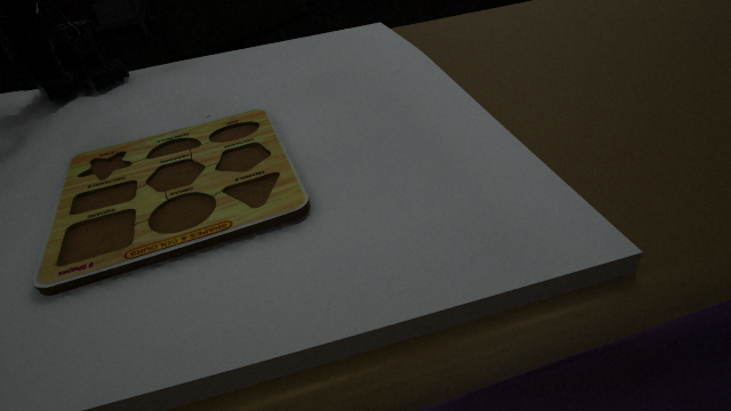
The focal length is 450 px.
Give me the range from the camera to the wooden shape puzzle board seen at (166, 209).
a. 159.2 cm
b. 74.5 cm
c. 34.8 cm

c

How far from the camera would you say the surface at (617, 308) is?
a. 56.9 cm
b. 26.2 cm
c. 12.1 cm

b

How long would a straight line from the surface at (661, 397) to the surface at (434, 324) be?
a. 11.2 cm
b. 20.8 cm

a

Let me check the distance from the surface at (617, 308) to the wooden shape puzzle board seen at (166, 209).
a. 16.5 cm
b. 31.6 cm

b

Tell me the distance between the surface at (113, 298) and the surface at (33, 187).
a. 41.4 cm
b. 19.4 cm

b

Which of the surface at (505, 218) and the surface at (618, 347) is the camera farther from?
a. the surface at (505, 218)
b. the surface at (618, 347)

a

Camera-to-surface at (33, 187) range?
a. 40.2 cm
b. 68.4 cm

a

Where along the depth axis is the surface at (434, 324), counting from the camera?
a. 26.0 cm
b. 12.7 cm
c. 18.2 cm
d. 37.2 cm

a

